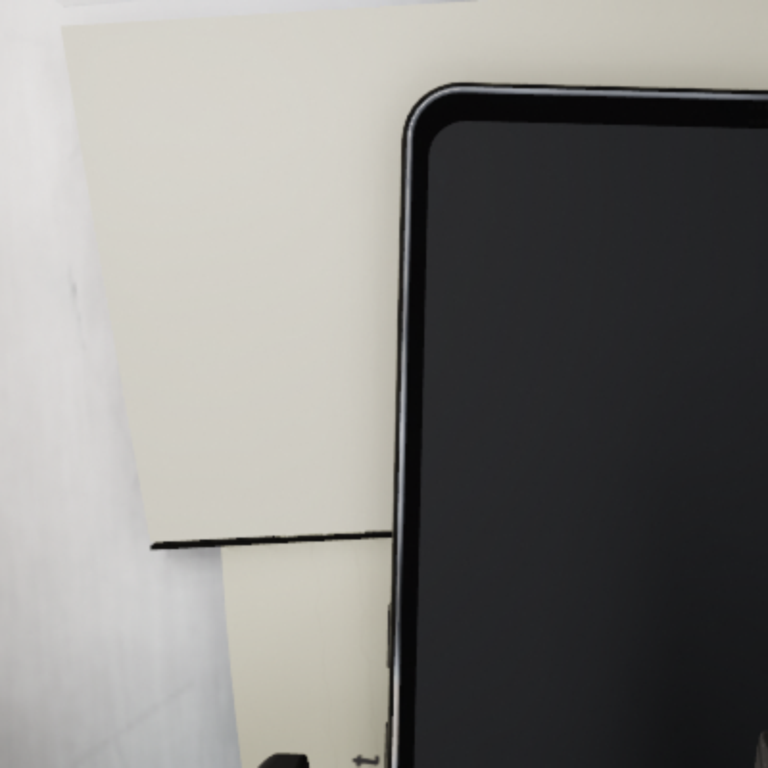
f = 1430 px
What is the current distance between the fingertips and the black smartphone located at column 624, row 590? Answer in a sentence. The distance from the fingertips to the black smartphone located at column 624, row 590 is 15 centimetres.
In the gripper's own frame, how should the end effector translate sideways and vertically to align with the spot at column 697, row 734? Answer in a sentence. To center the spot at column 697, row 734 on the tool axis, the gripper moves 3 centimetres right and 10 centimetres down.
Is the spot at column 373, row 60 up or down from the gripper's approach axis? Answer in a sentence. In the gripper's own frame, pointing straight at the spot at column 373, row 60 requires the gripper to move up.
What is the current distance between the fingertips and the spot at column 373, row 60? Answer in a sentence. The distance from the fingertips to the spot at column 373, row 60 is 18 centimetres.
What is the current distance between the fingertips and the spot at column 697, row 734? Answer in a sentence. The distance from the fingertips to the spot at column 697, row 734 is 16 centimetres.
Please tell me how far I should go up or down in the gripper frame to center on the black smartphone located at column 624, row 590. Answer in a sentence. For the arm to point straight at the black smartphone located at column 624, row 590, its up/down shift in the gripper frame is 7 centimetres down.
